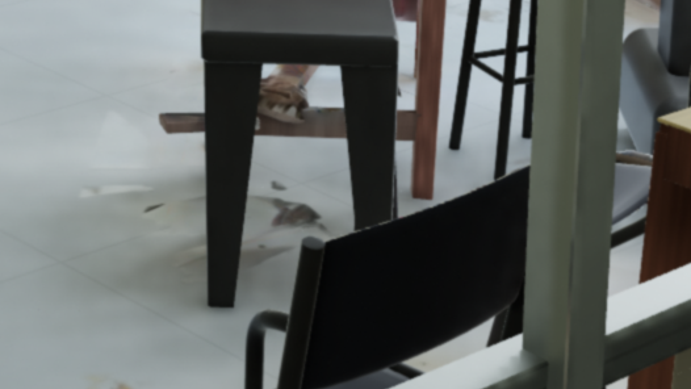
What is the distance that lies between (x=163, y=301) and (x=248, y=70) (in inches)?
18.44

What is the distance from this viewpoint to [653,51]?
5177mm

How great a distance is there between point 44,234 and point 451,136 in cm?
93.3

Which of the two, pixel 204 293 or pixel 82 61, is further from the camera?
pixel 82 61

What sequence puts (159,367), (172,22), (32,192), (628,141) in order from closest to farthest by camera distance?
(159,367) → (32,192) → (628,141) → (172,22)

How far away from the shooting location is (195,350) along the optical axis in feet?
14.35

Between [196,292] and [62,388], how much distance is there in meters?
0.43

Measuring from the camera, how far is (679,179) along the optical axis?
10.476 ft

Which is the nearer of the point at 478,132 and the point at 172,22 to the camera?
the point at 478,132

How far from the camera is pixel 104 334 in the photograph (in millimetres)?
4410

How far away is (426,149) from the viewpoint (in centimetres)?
497.5

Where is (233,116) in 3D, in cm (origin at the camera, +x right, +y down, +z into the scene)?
(-19.1, -13.3, 438.1)

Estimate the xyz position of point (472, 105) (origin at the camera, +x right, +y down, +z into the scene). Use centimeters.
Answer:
(27.1, -19.0, 550.4)

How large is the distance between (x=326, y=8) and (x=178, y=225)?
1.999 ft

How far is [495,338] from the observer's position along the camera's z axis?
419.0cm

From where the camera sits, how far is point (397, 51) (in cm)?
435.0

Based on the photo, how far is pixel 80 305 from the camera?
4.51 m
